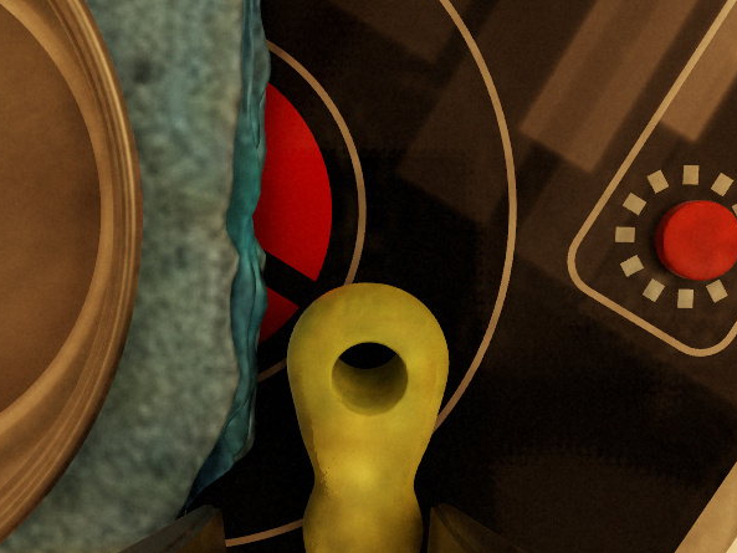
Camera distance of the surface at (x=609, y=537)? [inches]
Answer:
Looks like 5.5 inches.
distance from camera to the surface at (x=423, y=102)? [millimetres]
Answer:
133 millimetres from the camera.
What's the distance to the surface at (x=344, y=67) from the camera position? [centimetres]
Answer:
The camera is 13.2 centimetres from the surface at (x=344, y=67).
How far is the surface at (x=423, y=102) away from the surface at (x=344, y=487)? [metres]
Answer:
Looks like 0.059 metres.
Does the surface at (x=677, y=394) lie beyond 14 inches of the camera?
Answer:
No.
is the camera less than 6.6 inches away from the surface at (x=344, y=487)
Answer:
Yes.
